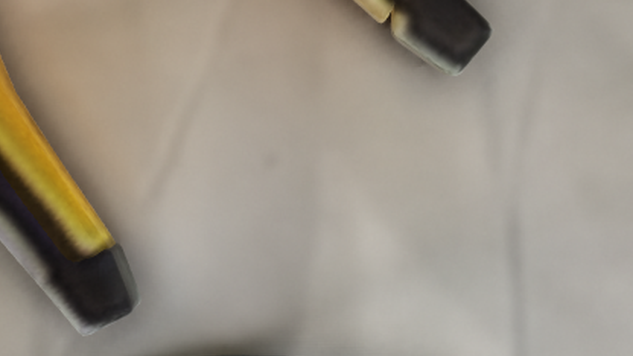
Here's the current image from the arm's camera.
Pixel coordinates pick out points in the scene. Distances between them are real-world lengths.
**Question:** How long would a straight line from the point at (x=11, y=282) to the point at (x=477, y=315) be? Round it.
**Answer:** Roughly 3 in.

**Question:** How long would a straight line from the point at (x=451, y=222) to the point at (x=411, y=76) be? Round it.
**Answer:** Roughly 1 in.

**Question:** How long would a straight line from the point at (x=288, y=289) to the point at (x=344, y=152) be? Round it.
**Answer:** Roughly 1 in.

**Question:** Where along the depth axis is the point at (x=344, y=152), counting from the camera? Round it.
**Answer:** Its depth is about 7 in.

